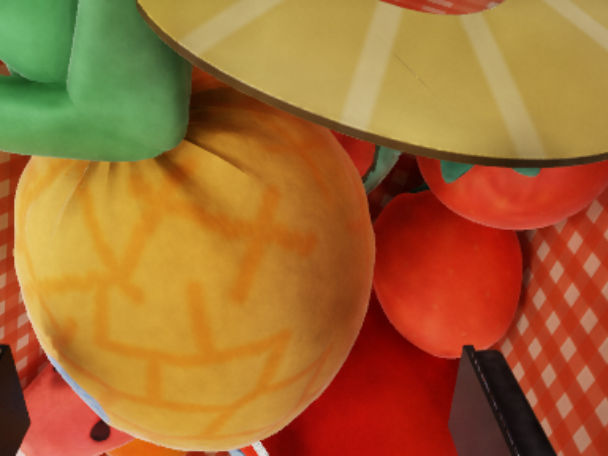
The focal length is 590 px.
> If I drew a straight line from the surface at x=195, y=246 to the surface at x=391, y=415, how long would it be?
It comes to 10.3 centimetres.
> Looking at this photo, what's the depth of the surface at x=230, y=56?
It's about 7.5 centimetres away.
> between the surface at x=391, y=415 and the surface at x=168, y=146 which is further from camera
The surface at x=391, y=415 is further.
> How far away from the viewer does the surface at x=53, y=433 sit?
It's 19.0 centimetres away.
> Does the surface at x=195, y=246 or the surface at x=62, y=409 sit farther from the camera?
Farther: the surface at x=62, y=409
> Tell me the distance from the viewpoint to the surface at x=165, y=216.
Approximately 10.1 centimetres.
